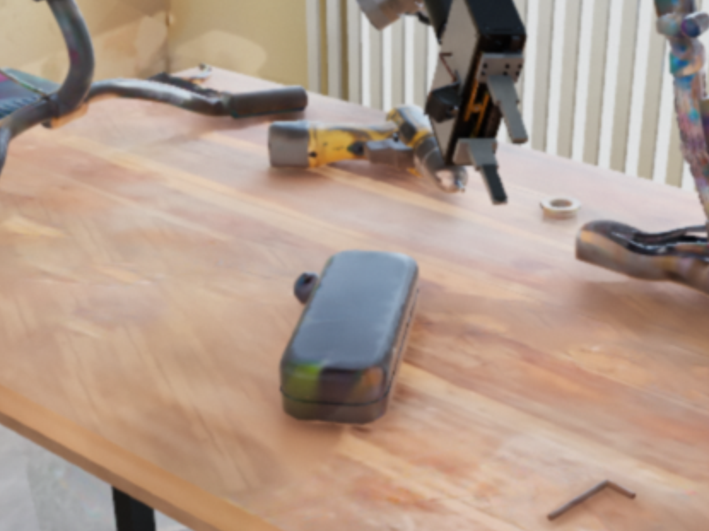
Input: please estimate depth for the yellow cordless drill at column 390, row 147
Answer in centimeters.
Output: 136.4 cm.
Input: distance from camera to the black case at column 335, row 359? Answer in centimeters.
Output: 91.8 cm.
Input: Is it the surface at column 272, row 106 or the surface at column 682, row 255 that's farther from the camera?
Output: The surface at column 272, row 106.
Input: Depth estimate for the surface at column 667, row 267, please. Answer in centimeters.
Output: 109.2 cm.
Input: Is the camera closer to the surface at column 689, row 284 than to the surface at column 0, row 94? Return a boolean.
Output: True
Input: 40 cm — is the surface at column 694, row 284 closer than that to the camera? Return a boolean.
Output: False
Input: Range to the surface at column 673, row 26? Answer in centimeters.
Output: 101.0 cm.
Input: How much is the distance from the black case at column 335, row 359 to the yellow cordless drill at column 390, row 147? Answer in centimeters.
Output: 48.7 cm.
